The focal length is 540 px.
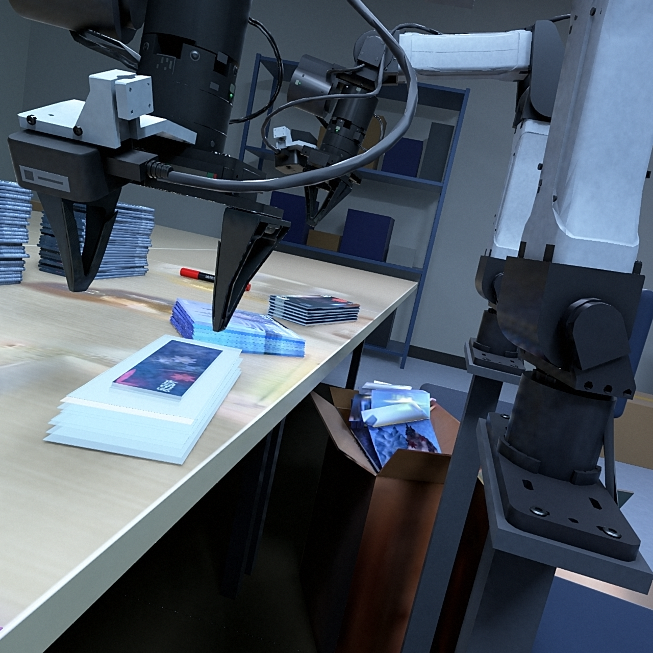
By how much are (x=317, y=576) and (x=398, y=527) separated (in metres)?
0.335

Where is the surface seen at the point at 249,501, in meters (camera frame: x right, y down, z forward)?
(-0.175, 0.396, 1.225)

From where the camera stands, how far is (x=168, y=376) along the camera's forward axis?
39.4 centimetres

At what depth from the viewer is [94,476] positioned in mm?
288

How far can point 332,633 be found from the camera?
3.557 feet

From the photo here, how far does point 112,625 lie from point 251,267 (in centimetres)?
109.2

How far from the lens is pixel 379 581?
1043 mm

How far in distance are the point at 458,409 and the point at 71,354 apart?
132.1 cm

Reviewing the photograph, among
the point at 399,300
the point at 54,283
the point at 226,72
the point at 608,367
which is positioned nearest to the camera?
the point at 226,72

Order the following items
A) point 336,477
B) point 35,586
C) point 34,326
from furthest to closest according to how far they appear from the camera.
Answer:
point 336,477, point 34,326, point 35,586

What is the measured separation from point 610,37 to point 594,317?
0.162 metres

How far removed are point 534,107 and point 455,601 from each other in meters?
0.981

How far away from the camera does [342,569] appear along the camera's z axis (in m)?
1.093

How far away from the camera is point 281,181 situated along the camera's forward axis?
241mm

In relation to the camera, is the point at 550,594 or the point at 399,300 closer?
the point at 550,594

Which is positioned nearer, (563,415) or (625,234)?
(625,234)

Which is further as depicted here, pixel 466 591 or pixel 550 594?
pixel 466 591

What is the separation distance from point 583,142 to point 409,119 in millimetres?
138

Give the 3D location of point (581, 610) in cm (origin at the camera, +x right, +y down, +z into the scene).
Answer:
(35.7, 39.8, 75.5)

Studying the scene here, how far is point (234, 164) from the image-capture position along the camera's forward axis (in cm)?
29.4

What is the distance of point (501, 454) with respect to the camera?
0.381m

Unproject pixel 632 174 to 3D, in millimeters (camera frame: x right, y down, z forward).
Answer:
(186, -92, 327)

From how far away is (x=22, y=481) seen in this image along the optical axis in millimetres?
270
